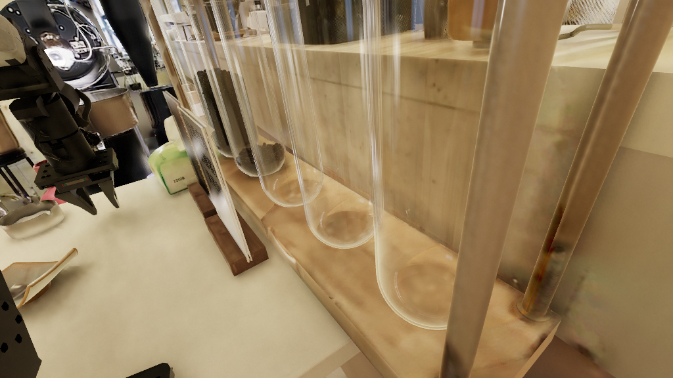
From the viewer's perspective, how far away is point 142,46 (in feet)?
5.623

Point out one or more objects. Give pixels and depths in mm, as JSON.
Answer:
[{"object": "white sign", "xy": [229, 242], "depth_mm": 409}, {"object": "round metal container", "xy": [37, 218], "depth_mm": 513}, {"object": "brown rimmed dish", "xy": [18, 276], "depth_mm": 398}]

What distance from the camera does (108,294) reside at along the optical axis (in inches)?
14.97

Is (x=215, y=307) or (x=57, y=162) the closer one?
(x=215, y=307)

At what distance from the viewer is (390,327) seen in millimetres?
266

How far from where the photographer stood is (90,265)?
0.433m

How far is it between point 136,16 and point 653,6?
2146mm

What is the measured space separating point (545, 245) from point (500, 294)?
81mm

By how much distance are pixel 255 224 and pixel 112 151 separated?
0.942 ft

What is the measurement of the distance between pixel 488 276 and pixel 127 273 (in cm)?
45.7

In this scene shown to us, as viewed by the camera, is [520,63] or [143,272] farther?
[143,272]

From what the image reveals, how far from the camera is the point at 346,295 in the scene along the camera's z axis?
0.988 feet

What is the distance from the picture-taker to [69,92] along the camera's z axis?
0.481 m

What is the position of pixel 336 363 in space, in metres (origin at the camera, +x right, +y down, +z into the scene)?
(0.000, 0.175, 0.296)

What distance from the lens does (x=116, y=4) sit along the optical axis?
1572 mm

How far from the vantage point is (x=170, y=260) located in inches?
16.68

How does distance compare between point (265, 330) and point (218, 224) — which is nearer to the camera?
point (265, 330)

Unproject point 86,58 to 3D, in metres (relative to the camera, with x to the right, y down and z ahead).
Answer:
(-1.284, -0.673, 1.516)
